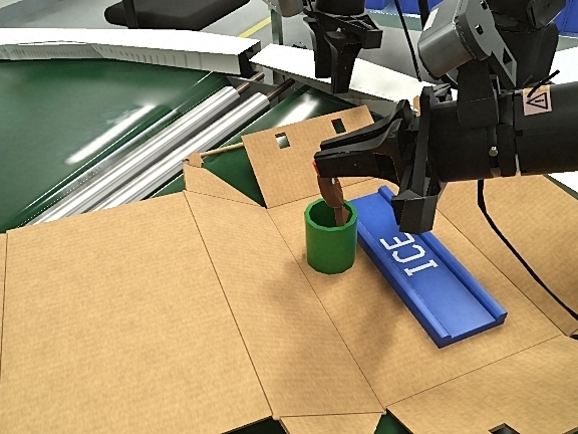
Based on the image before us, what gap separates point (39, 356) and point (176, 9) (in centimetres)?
204.3

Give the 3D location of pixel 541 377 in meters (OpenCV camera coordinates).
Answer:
(0.175, 0.111, 0.360)

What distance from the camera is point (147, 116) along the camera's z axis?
73.6 cm

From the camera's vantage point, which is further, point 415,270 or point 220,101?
point 220,101

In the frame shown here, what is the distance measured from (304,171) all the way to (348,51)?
0.493ft

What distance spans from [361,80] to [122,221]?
39.5 centimetres

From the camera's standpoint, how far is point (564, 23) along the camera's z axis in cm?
194.0

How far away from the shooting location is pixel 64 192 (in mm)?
615

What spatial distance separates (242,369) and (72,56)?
0.763 metres

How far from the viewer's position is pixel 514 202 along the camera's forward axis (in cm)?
49.3

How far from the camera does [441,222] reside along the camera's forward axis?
520 mm

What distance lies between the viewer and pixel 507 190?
504 millimetres

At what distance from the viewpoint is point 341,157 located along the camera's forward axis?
38.4 cm

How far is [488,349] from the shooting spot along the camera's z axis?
403mm

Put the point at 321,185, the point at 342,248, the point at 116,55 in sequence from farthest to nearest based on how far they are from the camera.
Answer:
1. the point at 116,55
2. the point at 342,248
3. the point at 321,185

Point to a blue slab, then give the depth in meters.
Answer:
(451, 310), 0.422 meters

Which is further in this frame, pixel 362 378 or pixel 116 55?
pixel 116 55

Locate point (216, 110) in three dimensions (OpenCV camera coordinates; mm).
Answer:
(-108, -158, 758)
